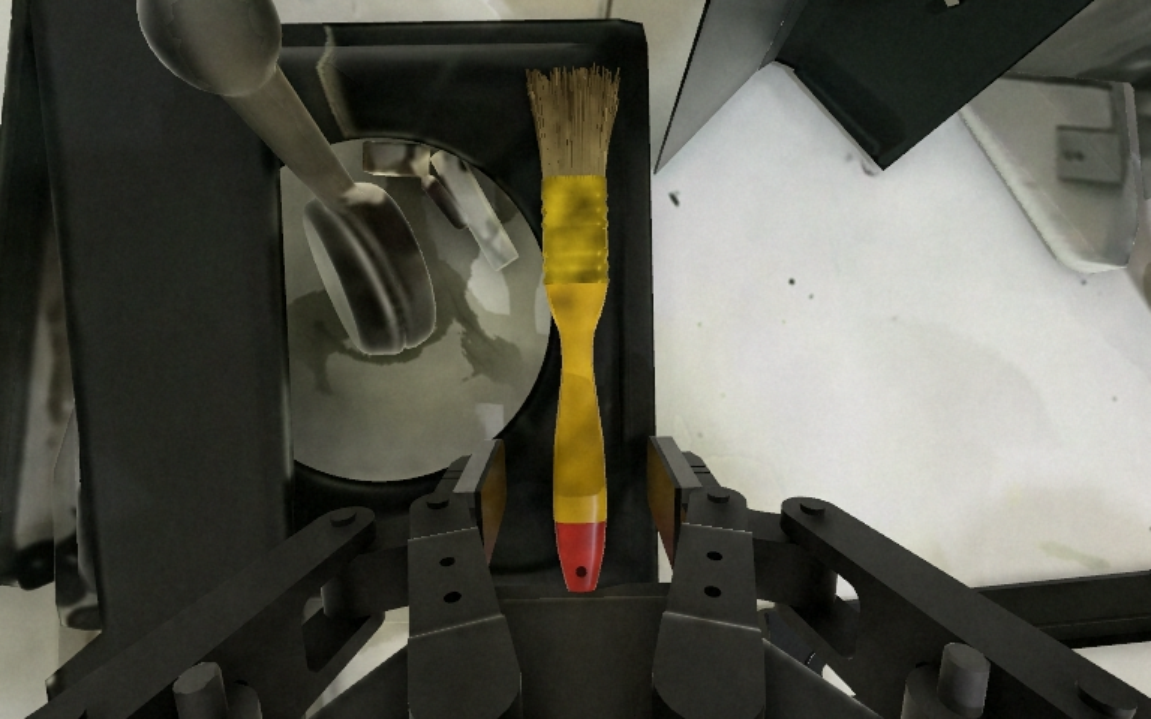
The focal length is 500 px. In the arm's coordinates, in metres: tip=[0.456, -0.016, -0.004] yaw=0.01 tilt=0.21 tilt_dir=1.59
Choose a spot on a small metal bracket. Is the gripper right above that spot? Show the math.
Small metal bracket: pixel (489, 235)
Going straight down, the gripper lands at: (576, 471)
Error right in the picture ≈ -0.034 m
Error up in the picture ≈ 0.087 m
Picture right, in the arm's axes = (cos(yaw), sin(yaw)) = (cos(0.01), sin(0.01)) = (1.000, 0.010)
Picture up, in the arm's axes = (-sin(yaw), cos(yaw)) = (-0.010, 1.000)
Move = error right * picture right + error up * picture up = -0.034 * (1.000, 0.010) + 0.087 * (-0.010, 1.000) = (-0.035, 0.087) m
Goal = tip + move = (0.456, -0.016) + (-0.035, 0.087) = (0.421, 0.071) m
Length of the move = sqrt((-0.035)^2 + 0.087^2) = 0.094 m
Lined up (within 0.02 m)? 0.094 >= 0.02, so no
